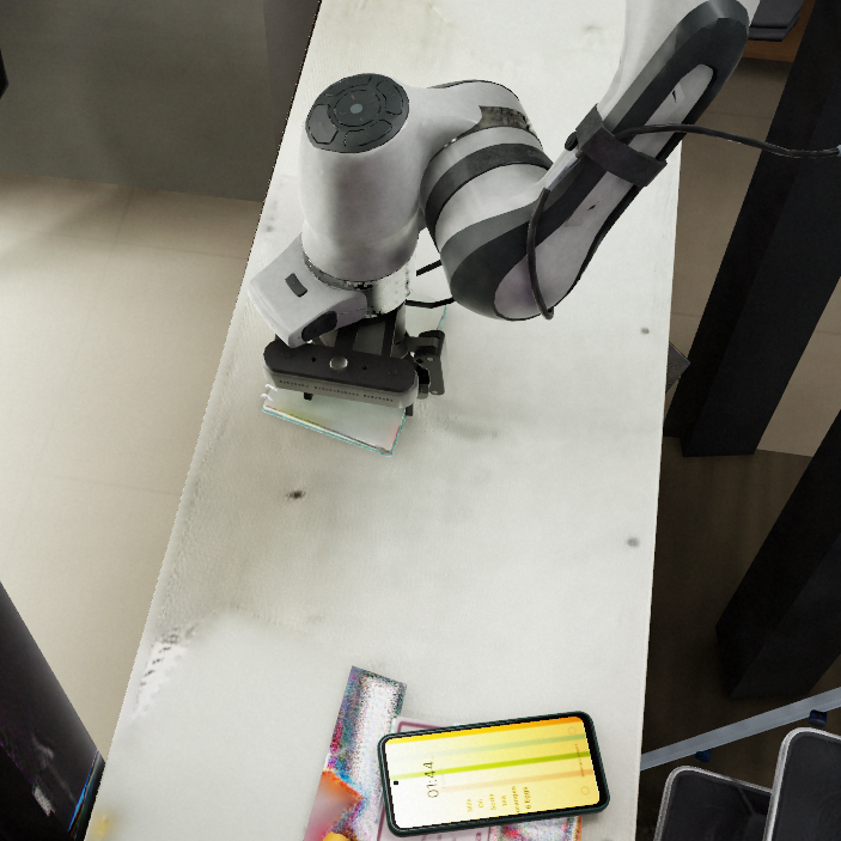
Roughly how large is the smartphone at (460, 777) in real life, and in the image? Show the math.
True size ~ 17.1 cm
Edge pixels: (381, 787), (601, 760)
Size in the image = sqrt((601 - 381)**2 + (787 - 760)**2) = 222 px
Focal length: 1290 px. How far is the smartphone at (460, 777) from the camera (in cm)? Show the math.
Distance = focal length * true size / size in the image = 1290 * 17.1 / 222 = 99.4 cm
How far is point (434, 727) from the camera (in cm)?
102.0
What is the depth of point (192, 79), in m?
2.691
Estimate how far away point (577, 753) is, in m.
0.997
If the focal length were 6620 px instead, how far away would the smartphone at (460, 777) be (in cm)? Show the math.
Distance = focal length * true size / size in the image = 6620 * 17.1 / 222 = 509.9 cm
